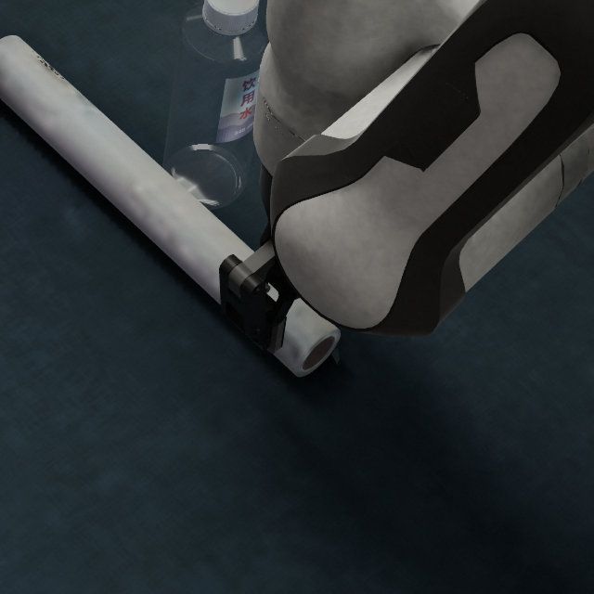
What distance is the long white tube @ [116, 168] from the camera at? 116.4 centimetres
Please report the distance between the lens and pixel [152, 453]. 110.0 centimetres
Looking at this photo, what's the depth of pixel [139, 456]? 109.8 centimetres
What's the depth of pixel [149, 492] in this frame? 108.6 centimetres
